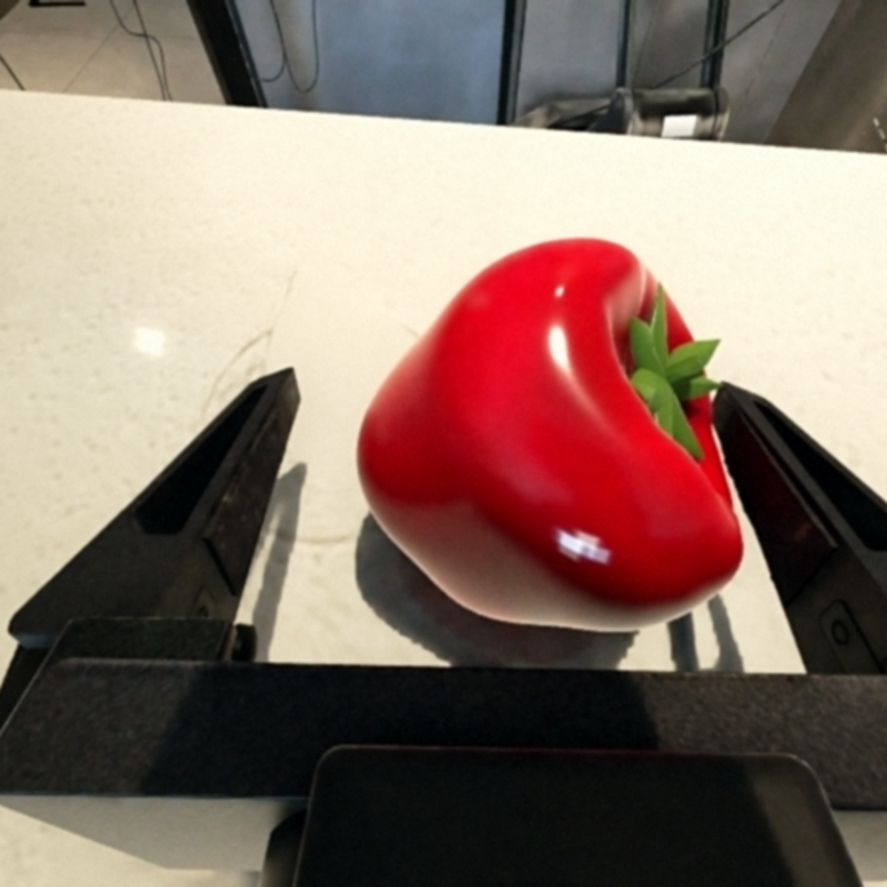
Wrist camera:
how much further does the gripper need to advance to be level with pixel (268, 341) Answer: Around 4.8 cm.
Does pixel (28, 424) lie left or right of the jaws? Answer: Left.
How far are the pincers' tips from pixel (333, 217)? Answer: Around 12.2 cm.
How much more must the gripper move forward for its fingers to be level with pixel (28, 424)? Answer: Around 1.7 cm.
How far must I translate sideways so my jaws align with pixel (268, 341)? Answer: 7.5 cm left.
